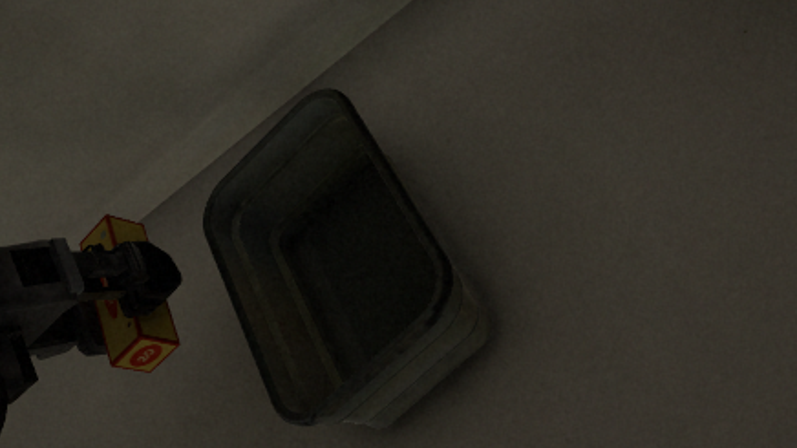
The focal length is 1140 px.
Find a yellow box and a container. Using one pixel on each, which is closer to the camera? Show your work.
Yellow box: at (159, 341), depth ≈ 57.7 cm
Container: at (295, 258), depth ≈ 65.7 cm
Compare the depths: 57.7 < 65.7
Closer: yellow box
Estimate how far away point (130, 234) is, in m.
0.62
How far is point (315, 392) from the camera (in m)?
0.56
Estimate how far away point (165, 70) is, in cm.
68.8
